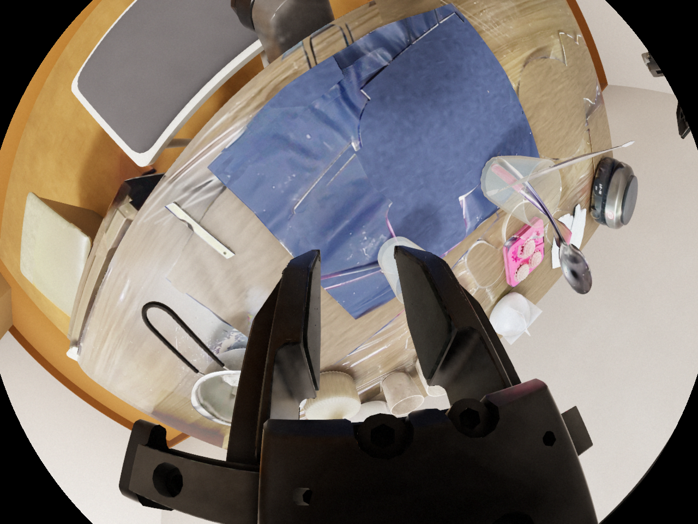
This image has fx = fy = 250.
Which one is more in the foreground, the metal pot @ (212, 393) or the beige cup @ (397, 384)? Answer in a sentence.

The metal pot @ (212, 393) and the beige cup @ (397, 384) differ in depth, and the closer of them is the metal pot.

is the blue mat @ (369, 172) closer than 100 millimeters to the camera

No

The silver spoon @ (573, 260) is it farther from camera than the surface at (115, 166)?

No

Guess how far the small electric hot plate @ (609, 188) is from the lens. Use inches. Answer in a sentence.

The small electric hot plate @ (609, 188) appears at a camera distance of 10.7 inches.

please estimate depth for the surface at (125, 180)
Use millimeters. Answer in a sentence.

From where the picture was taken, the surface at (125, 180) is about 271 millimeters away.

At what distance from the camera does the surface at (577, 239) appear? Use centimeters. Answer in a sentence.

The estimated depth of the surface at (577, 239) from the camera is 34.6 centimeters.

